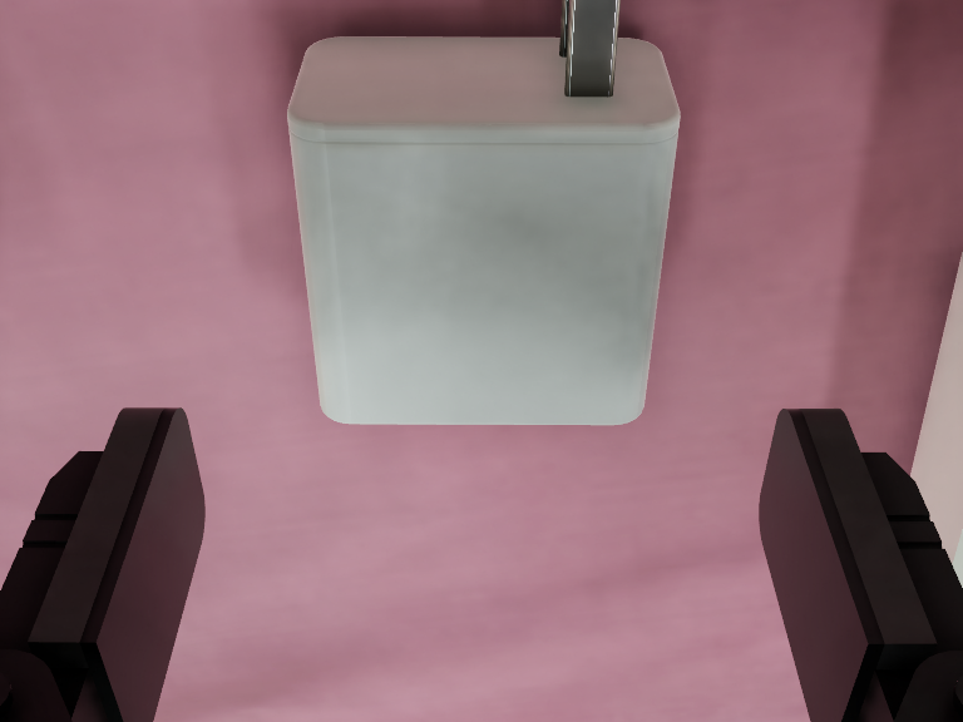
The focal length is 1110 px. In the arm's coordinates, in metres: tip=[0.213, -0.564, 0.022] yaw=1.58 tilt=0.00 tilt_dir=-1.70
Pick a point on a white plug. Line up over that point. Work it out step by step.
White plug: at (428, 268)
Going straight down, the gripper lands at: (482, 352)
Gap right in the picture ~ -0.008 m
Gap up in the picture ~ 0.014 m
Picture right, in the arm's axes = (cos(yaw), sin(yaw)) = (cos(1.58), sin(1.58)) = (-0.009, 1.000)
Picture up, in the arm's axes = (-sin(yaw), cos(yaw)) = (-1.000, -0.009)
Move = gap right * picture right + gap up * picture up = -0.008 * (-0.009, 1.000) + 0.014 * (-1.000, -0.009) = (-0.014, -0.008) m
New position = tip + move = (0.213, -0.564) + (-0.014, -0.008) = (0.199, -0.572) m
Distance to move = sqrt((-0.014)**2 + (-0.008)**2) = 0.016 m
Lined up to begin with (within 0.02 m)? 0.016 < 0.02, so yes
